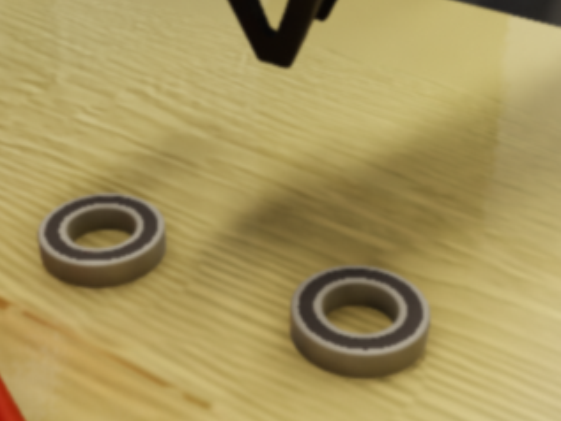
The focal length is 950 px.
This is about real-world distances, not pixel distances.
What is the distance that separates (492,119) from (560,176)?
0.062m

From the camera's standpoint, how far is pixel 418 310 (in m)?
0.370

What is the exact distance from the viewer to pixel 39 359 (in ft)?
1.184

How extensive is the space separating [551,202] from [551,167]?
33mm

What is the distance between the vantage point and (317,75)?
1.857 feet

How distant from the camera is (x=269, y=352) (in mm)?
367

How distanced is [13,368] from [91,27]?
1.041 feet

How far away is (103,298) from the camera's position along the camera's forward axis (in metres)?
0.392

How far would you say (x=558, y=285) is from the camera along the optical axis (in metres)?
0.405

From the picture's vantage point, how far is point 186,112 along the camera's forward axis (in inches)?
20.68

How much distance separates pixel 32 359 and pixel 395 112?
0.258 metres

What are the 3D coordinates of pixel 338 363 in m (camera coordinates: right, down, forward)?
(0.022, 0.057, 0.352)

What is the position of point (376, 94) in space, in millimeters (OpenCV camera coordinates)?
(55, -67, 547)

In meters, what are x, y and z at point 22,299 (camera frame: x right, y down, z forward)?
(-0.107, 0.037, 0.390)

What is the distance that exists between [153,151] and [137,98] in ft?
0.197

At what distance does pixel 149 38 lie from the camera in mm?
605

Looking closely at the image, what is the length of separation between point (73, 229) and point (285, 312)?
105 mm

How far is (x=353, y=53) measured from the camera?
23.27 inches
